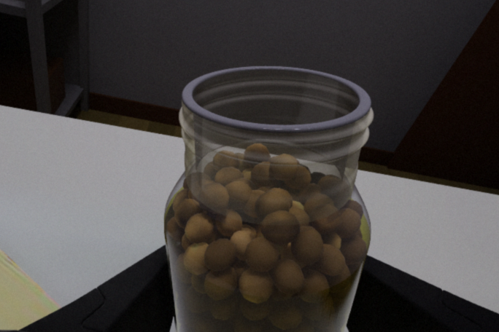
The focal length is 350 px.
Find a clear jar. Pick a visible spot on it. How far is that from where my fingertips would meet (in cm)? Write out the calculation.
Where the fingertips would meet: at (249, 263), depth ≈ 10.8 cm
Clear jar: at (292, 202), depth ≈ 5.9 cm
Ahead = object depth − fingertip depth = 5.9 − 10.8 = -4.9 cm
Right of the fingertips ≈ 0.3 cm
Down from the fingertips ≈ -2.4 cm
Straight-line distance = √(ahead² + right² + down²) = √((-4.9)² + 0.3² + (-2.4)²) = 5.5 cm
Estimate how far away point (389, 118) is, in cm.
156.5
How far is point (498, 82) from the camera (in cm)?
142.0
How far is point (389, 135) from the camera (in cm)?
162.3
